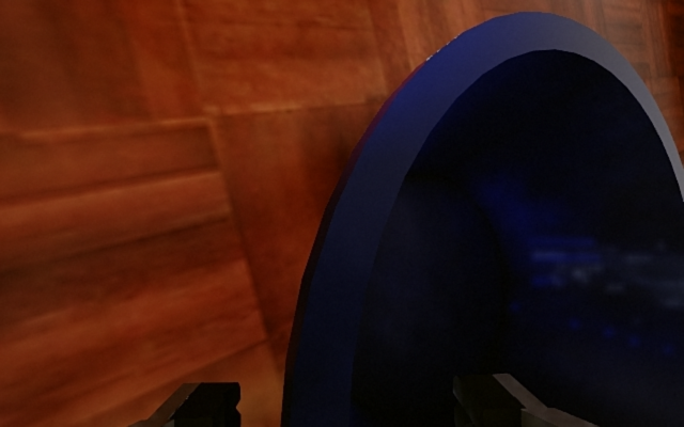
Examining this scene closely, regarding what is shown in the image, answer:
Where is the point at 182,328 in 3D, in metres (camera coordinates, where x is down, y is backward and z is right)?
(0.057, -0.141, -0.080)

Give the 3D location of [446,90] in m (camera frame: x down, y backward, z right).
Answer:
(-0.036, -0.082, 0.030)

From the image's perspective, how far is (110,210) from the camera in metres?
0.131

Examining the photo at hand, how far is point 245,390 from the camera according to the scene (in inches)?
6.04

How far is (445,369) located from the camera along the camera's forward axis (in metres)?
0.212

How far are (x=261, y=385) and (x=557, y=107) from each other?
0.221m

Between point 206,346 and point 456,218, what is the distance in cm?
19.0

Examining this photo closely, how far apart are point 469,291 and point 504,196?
0.262 ft

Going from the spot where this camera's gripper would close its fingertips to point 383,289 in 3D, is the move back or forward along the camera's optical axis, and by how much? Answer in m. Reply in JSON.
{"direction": "forward", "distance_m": 0.109}

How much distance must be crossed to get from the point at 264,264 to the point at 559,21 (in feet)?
0.571

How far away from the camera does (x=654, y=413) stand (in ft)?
0.561

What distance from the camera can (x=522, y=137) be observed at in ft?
0.567

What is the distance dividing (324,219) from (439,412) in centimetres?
21.3

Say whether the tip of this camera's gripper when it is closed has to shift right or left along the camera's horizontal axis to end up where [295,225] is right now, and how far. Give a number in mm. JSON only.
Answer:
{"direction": "left", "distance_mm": 29}

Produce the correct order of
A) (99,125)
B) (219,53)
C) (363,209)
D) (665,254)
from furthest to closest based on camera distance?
(665,254), (219,53), (99,125), (363,209)

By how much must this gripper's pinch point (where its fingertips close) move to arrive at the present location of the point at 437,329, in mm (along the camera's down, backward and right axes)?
(32, -129, 69)

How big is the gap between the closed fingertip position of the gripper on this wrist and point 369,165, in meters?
0.067

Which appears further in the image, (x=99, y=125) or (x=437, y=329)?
(x=437, y=329)

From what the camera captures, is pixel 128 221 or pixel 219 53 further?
pixel 219 53

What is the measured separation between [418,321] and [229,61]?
205 mm

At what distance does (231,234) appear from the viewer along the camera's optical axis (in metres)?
0.154

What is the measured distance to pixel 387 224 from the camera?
0.194 metres

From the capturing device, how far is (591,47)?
0.123 metres

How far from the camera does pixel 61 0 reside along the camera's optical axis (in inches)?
4.96

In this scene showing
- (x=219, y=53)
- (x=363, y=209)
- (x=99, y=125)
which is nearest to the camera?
(x=363, y=209)

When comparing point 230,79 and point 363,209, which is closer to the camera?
point 363,209

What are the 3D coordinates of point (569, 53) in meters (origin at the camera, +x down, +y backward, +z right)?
(-0.065, -0.116, 0.093)
